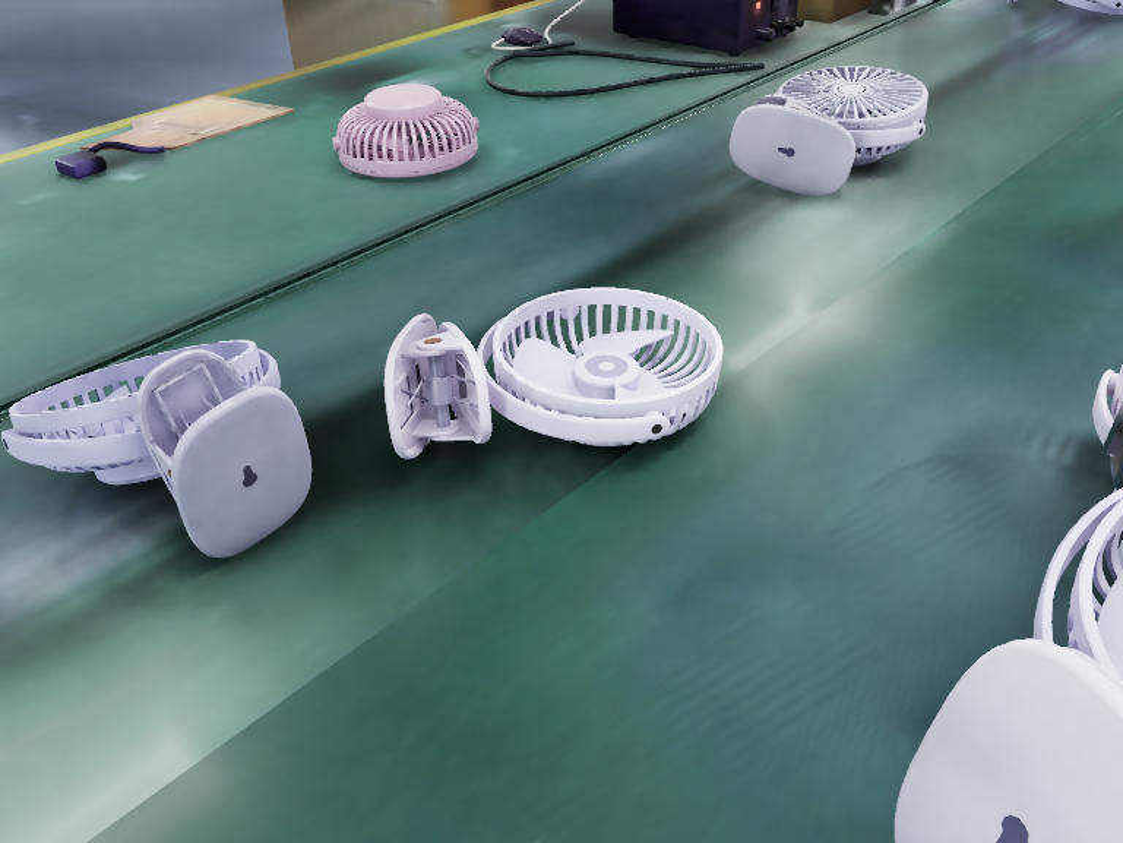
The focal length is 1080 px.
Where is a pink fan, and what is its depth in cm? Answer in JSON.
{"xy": [424, 114], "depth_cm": 103.6}
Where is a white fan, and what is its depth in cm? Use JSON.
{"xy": [224, 467], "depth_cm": 53.2}
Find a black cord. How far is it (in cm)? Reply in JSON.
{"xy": [715, 69], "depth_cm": 128.5}
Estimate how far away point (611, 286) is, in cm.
84.0
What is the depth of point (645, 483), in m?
0.609
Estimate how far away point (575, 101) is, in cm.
122.2
